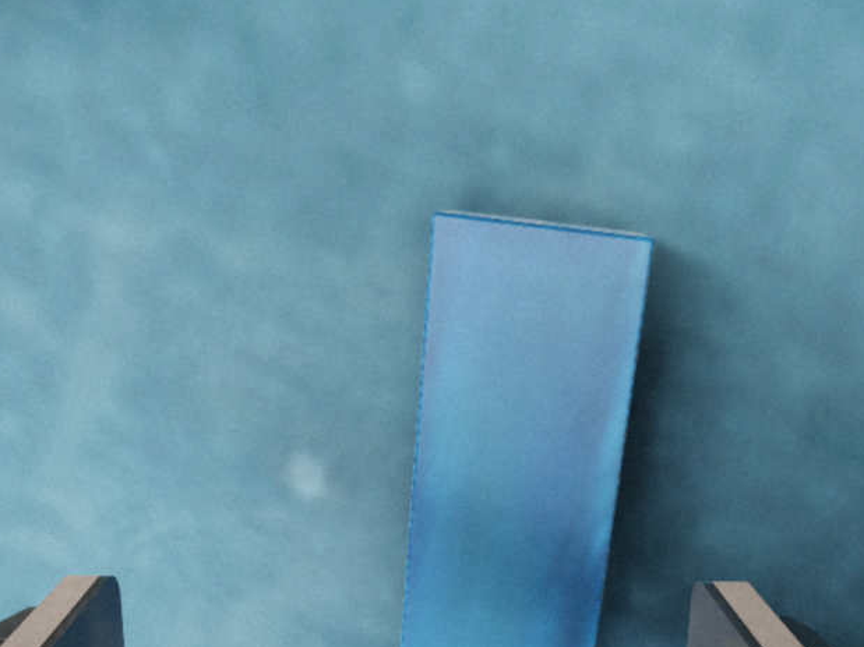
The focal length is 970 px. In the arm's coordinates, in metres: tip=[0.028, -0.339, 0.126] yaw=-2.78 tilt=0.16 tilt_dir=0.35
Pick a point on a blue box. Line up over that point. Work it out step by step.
Blue box: pixel (487, 385)
Going straight down, the gripper lands at: (471, 455)
Error right in the image ≈ 0.004 m
Error up in the image ≈ 0.018 m
Image right, in the arm's axes = (cos(yaw), sin(yaw)) = (cos(-2.78), sin(-2.78)) = (-0.935, -0.354)
Image up, in the arm's axes = (-sin(yaw), cos(yaw)) = (0.354, -0.935)
Move = error right × image right + error up × image up = 0.004 × (-0.935, -0.354) + 0.018 × (0.354, -0.935) = (0.003, -0.018) m
Goal = tip + move = (0.028, -0.339) + (0.003, -0.018) = (0.031, -0.357) m
Length of the move = √(0.003² + (-0.018)²) = 0.018 m
Already lined up (within 0.02 m)? 0.018 < 0.02, so yes
